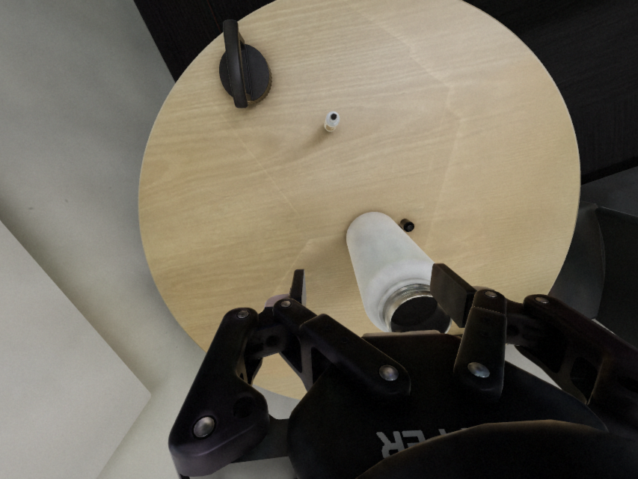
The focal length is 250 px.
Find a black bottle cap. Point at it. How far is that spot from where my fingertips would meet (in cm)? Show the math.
Where the fingertips would meet: at (365, 272), depth ≈ 17.3 cm
Black bottle cap: at (239, 76), depth ≈ 30.3 cm
Forward = object depth - fingertip depth = 30.3 - 17.3 = 13.0 cm
Right of the fingertips ≈ -12.8 cm
Down from the fingertips ≈ -21.9 cm
Total distance = sqrt(forward^2 + right^2 + down^2) = sqrt(13.0^2 + (-12.8)^2 + (-21.9)^2) = 28.5 cm
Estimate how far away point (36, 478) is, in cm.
25.8
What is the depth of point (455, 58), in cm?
35.0
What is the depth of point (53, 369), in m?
0.30
